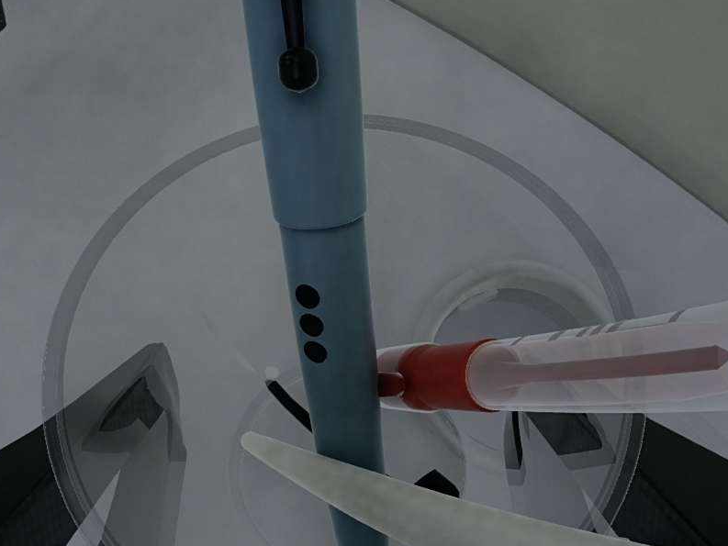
> Please report how much more distance separates the camera from the blue pen at (346, 406) than from pixel (39, 439). I need it in inches.
0.9 in
> What depth would a depth sensor at the camera report for pixel (301, 39)? I need it in inches.
2.4 in
> So how far away from us is pixel (319, 354) in this picture? I need it in inches.
3.3 in
> Pixel (339, 69) closer than 1 in to the lens? Write 1 for yes and 0 for no.
0
> Please tell me the depth of pixel (364, 298) as seen from the camera. I need it in inches.
3.2 in
> Say whether pixel (453, 368) is located less than 1.2 in from the camera that shot this. Write 1 for yes and 0 for no.
0
> How far back from the lens is pixel (554, 96)? I need it in inches.
8.3 in
